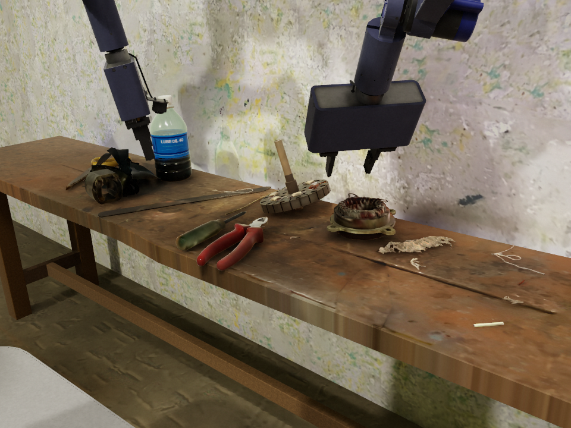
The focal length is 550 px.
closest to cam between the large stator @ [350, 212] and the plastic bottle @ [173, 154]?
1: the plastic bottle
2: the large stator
2
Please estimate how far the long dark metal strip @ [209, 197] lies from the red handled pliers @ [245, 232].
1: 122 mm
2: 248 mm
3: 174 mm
2
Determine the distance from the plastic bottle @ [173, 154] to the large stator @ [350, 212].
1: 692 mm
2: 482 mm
2
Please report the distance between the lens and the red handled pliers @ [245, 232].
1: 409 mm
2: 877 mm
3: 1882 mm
2
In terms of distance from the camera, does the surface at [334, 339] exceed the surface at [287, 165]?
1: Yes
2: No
1
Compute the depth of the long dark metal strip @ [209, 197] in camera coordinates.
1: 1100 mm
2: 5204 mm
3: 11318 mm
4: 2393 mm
1
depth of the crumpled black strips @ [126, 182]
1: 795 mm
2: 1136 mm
2
